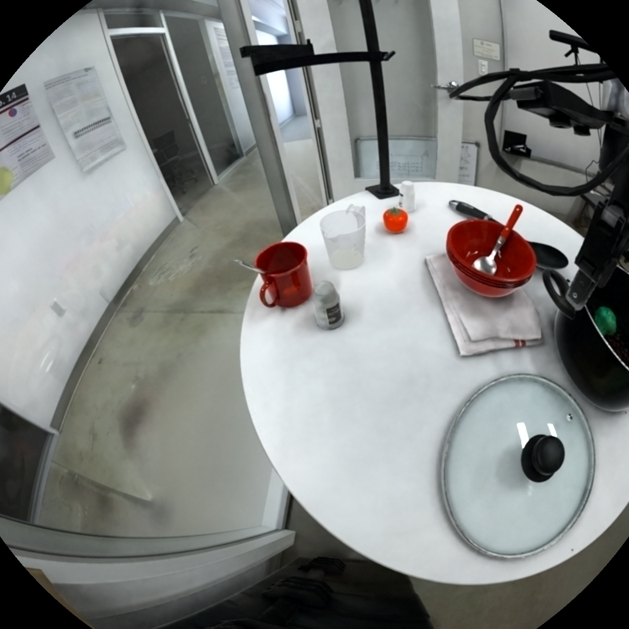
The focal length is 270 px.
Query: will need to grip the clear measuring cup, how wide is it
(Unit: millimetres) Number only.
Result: 73
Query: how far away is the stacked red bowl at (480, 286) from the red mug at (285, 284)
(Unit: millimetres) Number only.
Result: 303
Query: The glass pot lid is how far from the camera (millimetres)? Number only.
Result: 195
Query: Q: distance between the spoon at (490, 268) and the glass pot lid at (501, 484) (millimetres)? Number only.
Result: 342
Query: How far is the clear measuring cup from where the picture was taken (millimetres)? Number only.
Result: 421
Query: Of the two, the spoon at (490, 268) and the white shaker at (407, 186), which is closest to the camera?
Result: spoon
